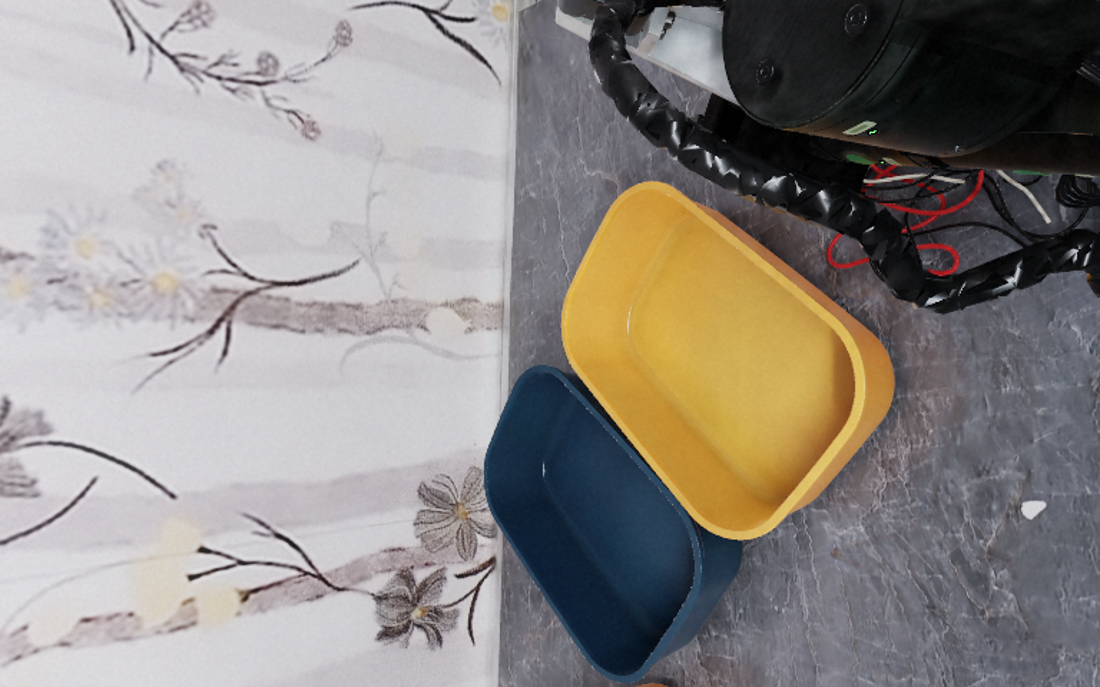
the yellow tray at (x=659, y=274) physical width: 163 mm
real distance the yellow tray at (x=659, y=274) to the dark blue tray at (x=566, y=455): 199 mm
